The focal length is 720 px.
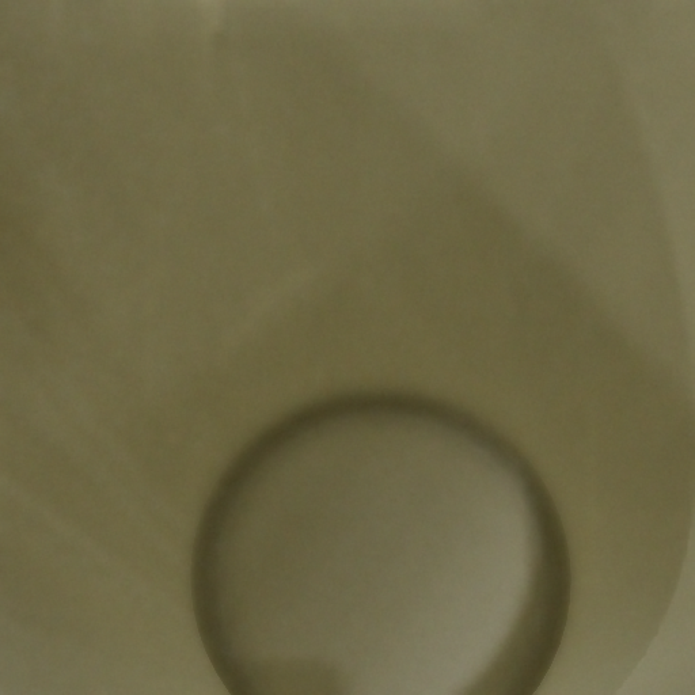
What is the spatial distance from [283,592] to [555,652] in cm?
4.6

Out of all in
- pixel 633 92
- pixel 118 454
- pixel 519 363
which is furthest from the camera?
pixel 519 363

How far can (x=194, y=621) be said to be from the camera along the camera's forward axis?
0.388 feet

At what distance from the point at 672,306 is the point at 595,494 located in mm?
39

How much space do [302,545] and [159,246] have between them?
63 mm

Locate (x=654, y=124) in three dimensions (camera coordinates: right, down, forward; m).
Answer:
(0.032, -0.023, 0.074)

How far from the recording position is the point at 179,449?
116 millimetres

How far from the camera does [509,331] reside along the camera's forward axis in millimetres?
114

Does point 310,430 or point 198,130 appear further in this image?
point 310,430

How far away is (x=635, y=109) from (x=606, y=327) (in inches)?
1.20

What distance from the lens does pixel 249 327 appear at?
0.116 m

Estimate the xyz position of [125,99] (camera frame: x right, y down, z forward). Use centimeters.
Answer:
(-2.4, -2.7, 7.8)

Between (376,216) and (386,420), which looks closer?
(376,216)

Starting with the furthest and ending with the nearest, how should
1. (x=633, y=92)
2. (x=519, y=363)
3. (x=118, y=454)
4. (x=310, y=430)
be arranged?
(x=310, y=430), (x=519, y=363), (x=118, y=454), (x=633, y=92)

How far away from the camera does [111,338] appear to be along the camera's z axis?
0.092 m

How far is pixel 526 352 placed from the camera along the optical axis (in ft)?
0.376

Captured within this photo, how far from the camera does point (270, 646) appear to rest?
0.120 m

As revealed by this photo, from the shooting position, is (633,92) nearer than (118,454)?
Yes

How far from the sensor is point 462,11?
79 millimetres

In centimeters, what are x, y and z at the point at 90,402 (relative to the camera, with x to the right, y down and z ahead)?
(-3.2, 0.7, 9.0)

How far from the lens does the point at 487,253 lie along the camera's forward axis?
105 millimetres

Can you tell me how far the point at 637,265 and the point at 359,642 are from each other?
0.248 ft

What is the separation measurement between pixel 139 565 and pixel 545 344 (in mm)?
67
